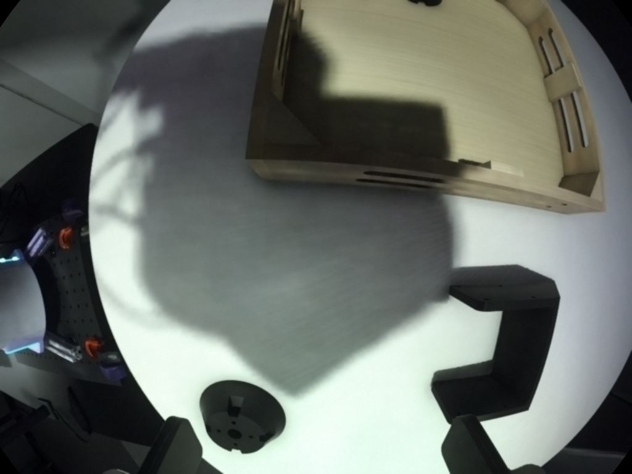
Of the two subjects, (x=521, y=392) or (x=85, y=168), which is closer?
(x=521, y=392)

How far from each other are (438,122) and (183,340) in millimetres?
258

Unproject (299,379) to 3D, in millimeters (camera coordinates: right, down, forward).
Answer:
(-13, 107, 175)

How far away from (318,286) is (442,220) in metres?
0.102

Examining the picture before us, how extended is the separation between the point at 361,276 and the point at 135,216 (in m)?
0.177

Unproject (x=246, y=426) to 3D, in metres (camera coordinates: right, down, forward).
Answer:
(-0.050, 0.137, 0.150)

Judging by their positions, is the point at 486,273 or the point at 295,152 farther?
the point at 486,273

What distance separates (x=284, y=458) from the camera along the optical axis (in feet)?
0.576

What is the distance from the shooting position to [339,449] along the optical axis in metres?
0.177

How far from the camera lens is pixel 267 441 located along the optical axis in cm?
15.4

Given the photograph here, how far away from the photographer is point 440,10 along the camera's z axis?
0.172m

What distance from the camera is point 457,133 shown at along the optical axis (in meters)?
0.173

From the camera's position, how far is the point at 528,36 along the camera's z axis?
0.175 meters

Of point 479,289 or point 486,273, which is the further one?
point 486,273

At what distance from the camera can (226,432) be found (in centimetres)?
15.0

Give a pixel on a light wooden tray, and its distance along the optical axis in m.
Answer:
[473, 73], 0.173 m

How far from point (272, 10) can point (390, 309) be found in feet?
0.714

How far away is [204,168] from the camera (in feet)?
0.561
